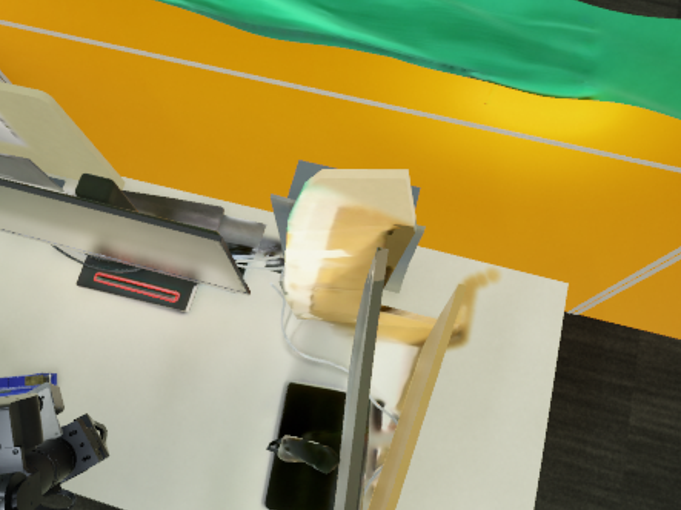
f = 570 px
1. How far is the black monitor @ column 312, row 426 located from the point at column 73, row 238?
53.3 cm
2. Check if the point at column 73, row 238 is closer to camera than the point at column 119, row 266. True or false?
true
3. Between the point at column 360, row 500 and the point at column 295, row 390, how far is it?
22.4 cm
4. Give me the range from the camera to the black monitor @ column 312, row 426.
103.9 cm
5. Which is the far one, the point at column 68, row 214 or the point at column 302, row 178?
the point at column 302, row 178
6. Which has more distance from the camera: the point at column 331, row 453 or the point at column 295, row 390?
the point at column 295, row 390
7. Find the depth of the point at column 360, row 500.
99.9 cm
